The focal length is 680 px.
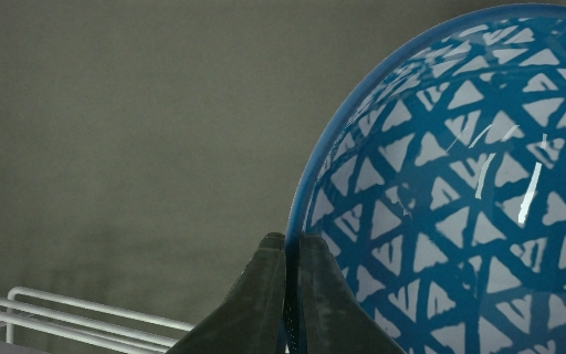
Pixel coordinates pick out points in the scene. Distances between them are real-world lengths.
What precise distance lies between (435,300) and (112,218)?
8.25 inches

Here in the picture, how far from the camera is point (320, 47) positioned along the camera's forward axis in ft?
1.055

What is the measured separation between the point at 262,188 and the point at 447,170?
0.154 meters

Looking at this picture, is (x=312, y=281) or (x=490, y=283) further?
(x=490, y=283)

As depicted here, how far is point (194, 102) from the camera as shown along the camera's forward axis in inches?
13.36

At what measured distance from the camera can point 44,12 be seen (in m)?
0.351

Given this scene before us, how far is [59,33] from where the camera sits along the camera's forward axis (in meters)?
0.350

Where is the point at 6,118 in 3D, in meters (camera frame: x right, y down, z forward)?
(-0.148, -0.031, 0.364)

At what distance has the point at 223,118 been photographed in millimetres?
337

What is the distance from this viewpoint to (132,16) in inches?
13.40

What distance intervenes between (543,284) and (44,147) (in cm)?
26.3

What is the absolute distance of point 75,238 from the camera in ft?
1.196

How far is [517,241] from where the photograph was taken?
20.0 cm

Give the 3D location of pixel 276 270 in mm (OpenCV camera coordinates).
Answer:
(-1, 16, 117)

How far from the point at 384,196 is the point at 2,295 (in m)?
0.271

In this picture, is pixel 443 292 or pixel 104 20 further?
pixel 104 20

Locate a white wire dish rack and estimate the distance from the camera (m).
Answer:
[61, 331], 0.281 m
